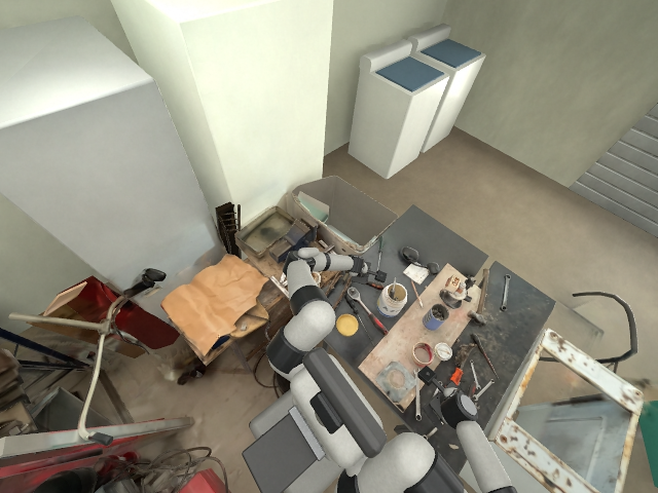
Given the pale wooden board at (x=399, y=348) and the surface at (x=394, y=90), return the one farther from the camera.
The surface at (x=394, y=90) is the farther one.
Given the grey metal plate at (x=400, y=392) and the brown paper sheet at (x=197, y=304), return the one farther from the camera.
The brown paper sheet is the farther one.
Given the white jar at (x=392, y=308) and the metal tray at (x=258, y=230), return the one farther from the camera.
The metal tray is the farther one.
Given the blue bench vise at (x=305, y=235) and the orange handled wire brush at (x=460, y=361), return the one farther from the camera.
The blue bench vise is the farther one.
Given the surface at (x=227, y=149) and the surface at (x=279, y=6), return the one farther from the camera.
The surface at (x=227, y=149) is the farther one.
Is the distance from the camera to the surface at (x=234, y=190) greater than the distance to the surface at (x=551, y=383)?
No.
